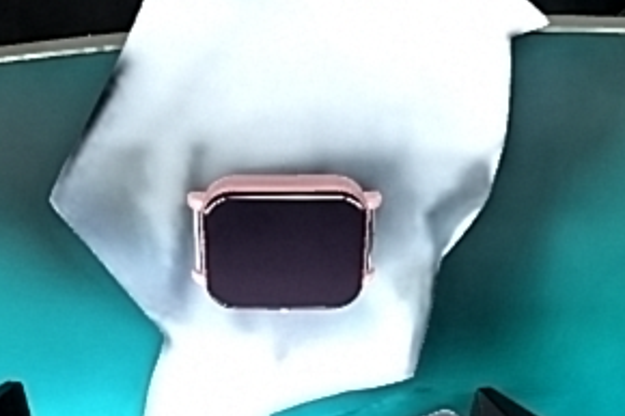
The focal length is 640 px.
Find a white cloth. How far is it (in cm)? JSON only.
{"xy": [326, 52], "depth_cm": 16.7}
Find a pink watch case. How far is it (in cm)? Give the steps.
Pixel: (324, 257)
Edge pixels: (196, 246), (372, 241)
Span in pixels = sqrt((372 - 196)**2 + (246 - 241)**2) = 176 px
Physical span ~ 4.9 cm
Depth = focal length * physical span / span in pixels = 640 * 4.9 / 176 = 17.8 cm
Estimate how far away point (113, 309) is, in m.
0.207
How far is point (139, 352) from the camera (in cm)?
21.3
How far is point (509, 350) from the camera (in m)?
0.207
